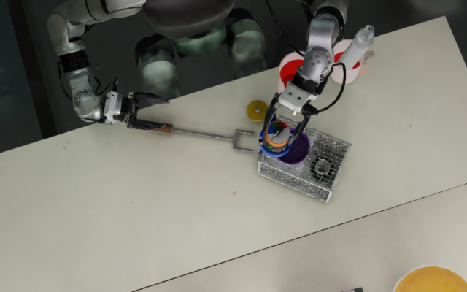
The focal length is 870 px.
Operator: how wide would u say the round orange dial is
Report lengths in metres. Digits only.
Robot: 0.05
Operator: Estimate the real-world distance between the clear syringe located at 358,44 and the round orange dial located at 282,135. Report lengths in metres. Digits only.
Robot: 0.29
